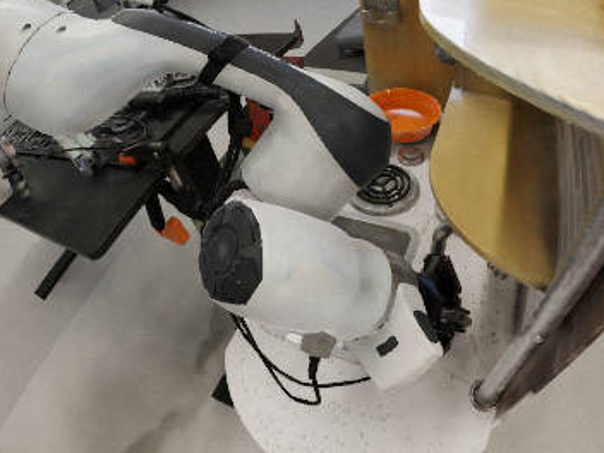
Input: what is distance between the surface at (520, 410) and the surface at (359, 174)
Output: It's about 96.3 centimetres.
Input: How far is the surface at (592, 337) from me, looking through this camera?
Output: 21.5 centimetres, roughly.
Input: Using depth, how far is the surface at (146, 371) from the surface at (373, 210)?
Output: About 93.0 centimetres, straight-line.
Input: Find the distance between the surface at (146, 371) and the camera.
Output: Somewhere near 116.2 centimetres.
Input: I'm wondering how far the surface at (592, 337) is from the surface at (122, 31).
Output: Straight line: 40.1 centimetres.
Input: Relative to the camera, is the surface at (122, 31) farther off than the surface at (548, 21)? Return a boolean.
Output: True
Input: distance camera the surface at (520, 410)
Output: Its depth is about 89.4 centimetres.
